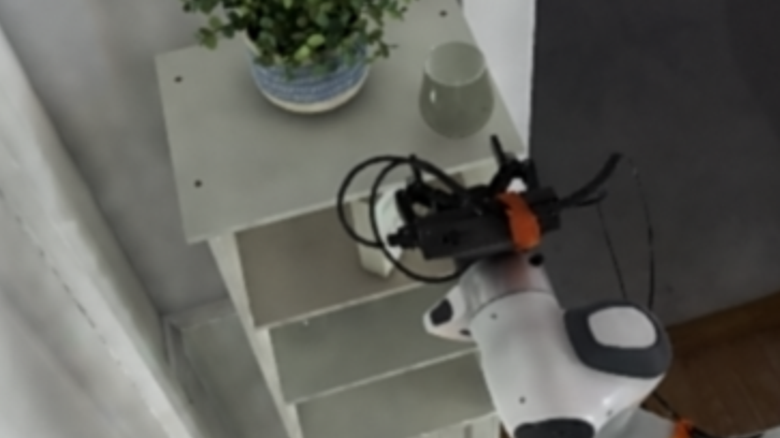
(1) Planning a pinch grasp on the stemless glass at (454,99): how wide is it (cm)?
Solution: 8.2 cm
(2) Depth reading at the potted plant at (325,61) (cm)?
Solution: 110.7 cm
